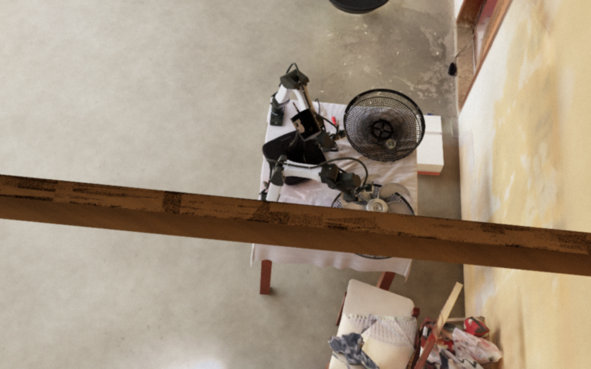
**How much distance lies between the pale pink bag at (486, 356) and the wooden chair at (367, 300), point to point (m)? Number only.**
0.66

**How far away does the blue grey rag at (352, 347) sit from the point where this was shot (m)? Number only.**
3.67

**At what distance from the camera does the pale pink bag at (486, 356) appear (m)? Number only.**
3.54

